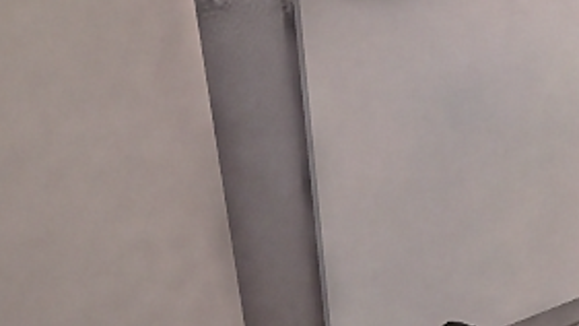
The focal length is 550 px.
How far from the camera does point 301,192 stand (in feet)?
0.61

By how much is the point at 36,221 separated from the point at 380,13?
12.1cm

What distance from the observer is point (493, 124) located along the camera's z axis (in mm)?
210

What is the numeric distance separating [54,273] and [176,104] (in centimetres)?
5.9

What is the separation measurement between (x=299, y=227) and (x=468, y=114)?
0.07 m

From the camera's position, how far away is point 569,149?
230 millimetres

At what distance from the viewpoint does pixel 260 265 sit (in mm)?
185

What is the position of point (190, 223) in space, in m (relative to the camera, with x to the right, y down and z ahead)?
(-0.031, 0.018, 0.165)

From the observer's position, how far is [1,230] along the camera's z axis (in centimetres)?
14.0

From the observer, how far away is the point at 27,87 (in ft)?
0.44

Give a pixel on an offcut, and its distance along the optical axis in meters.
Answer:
(530, 75), 0.212 meters

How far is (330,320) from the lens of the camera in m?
0.20

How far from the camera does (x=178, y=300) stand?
0.557 ft

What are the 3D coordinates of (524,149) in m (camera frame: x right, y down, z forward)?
(0.084, -0.006, 0.220)
